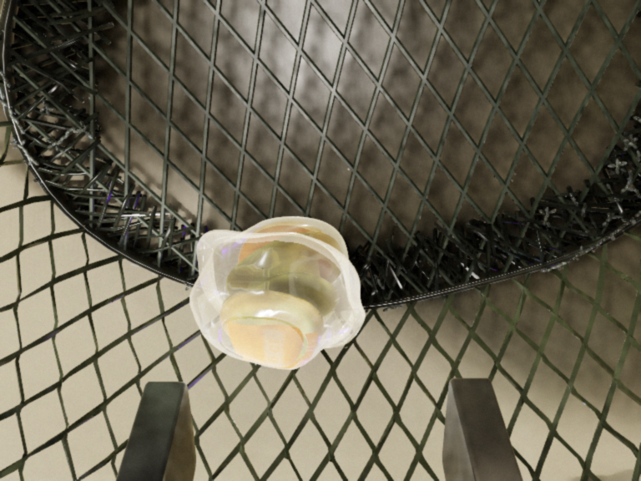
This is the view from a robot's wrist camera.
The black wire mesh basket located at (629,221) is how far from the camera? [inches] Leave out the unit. 6.5
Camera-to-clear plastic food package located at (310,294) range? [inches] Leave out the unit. 6.0
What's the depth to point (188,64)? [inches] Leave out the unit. 6.0
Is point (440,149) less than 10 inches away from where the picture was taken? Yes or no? Yes.
